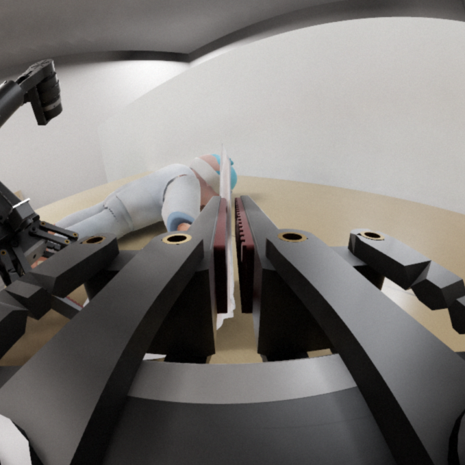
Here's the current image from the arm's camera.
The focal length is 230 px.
- How far must the jaws travel forward to reach the level of pixel column 72, row 227?
- about 0.226 m
- Align with pixel column 72, row 227: left or right?
- left
- In the camera on the hand, pixel column 72, row 227 is how much up or down from the gripper center line?
- down: 0.069 m
- Is the arm lined up on pixel column 172, row 205, give or take 0.04 m? Yes or no?
- no
- Give me the range from the camera to pixel column 172, row 205.
- about 0.364 m
